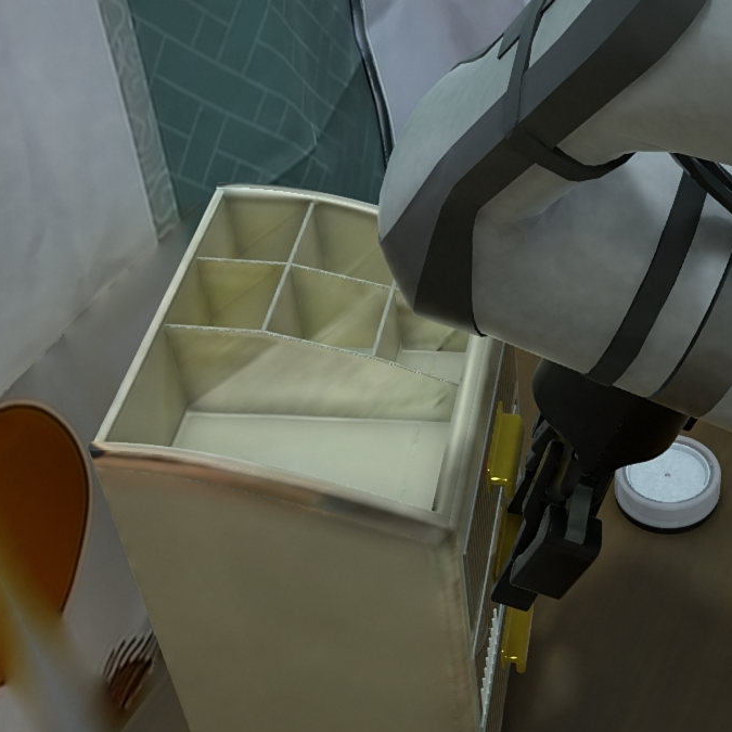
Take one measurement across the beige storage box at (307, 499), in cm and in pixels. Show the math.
Real size ≈ 18.3 cm
Edge pixels: (101, 484), (495, 514)
Size in pixels = √((495 - 101)² + (514 - 484)²) = 395 px
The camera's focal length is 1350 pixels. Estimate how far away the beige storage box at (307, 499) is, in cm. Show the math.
Distance from the camera = focal length · real size / size in pixels = 1350 · 18.3 / 395 = 62.5 cm
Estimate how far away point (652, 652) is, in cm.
83.7
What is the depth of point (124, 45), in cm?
68.2
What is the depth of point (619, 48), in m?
0.295
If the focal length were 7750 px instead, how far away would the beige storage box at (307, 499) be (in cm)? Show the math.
Distance from the camera = focal length · real size / size in pixels = 7750 · 18.3 / 395 = 359.1 cm
